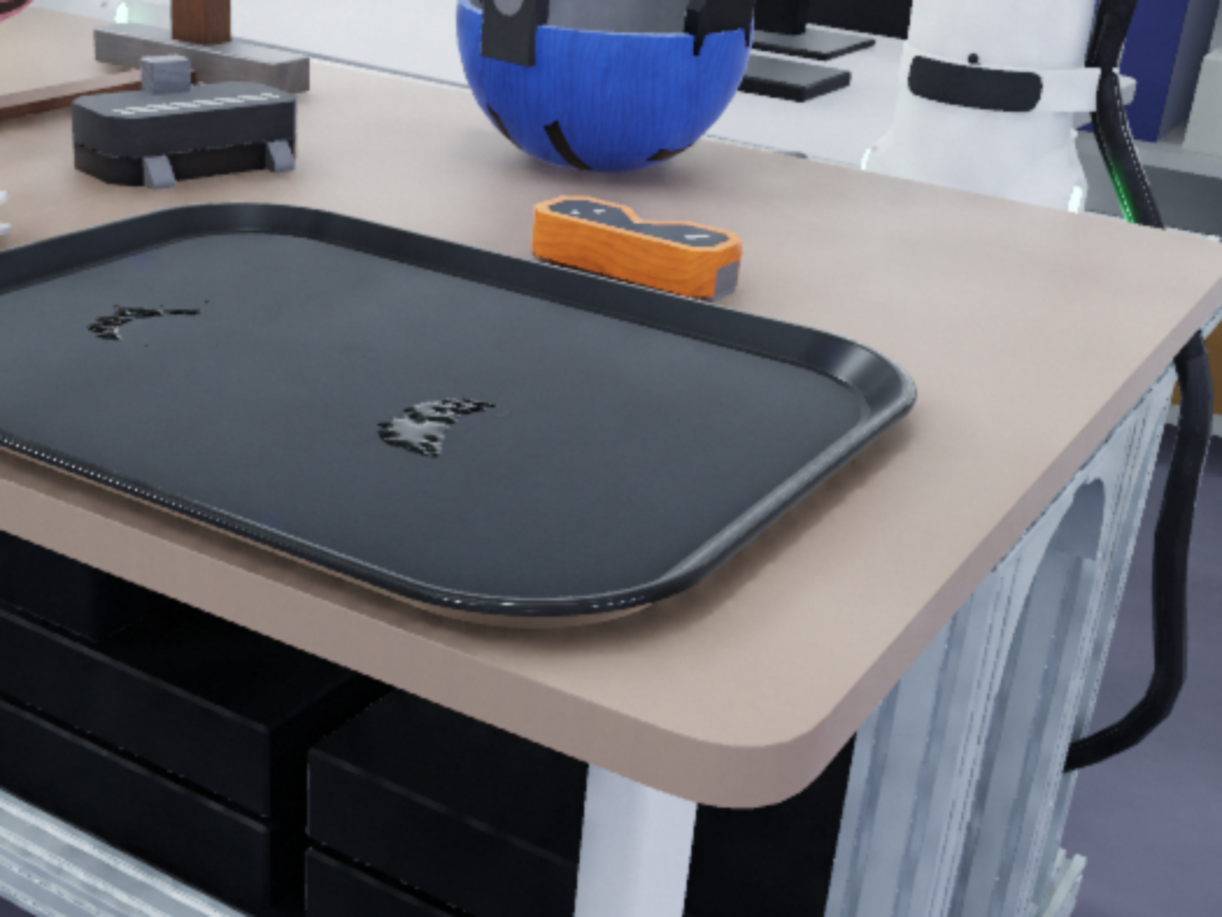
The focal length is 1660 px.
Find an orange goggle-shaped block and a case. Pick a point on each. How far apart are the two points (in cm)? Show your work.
Orange goggle-shaped block: pixel (676, 271), depth ≈ 69.5 cm
Case: pixel (119, 152), depth ≈ 79.9 cm
Difference in the image plane ≈ 26.8 cm
Depth difference = 79.9 − 69.5 = 10.4 cm
Distance = √(difference in the image plane² + depth difference²) = √(26.8² + 10.4²) = 28.7 cm
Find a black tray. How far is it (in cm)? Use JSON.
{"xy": [296, 336], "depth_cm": 62.2}
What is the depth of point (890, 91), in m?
1.831
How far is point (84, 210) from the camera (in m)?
0.766
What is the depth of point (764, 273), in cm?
74.5
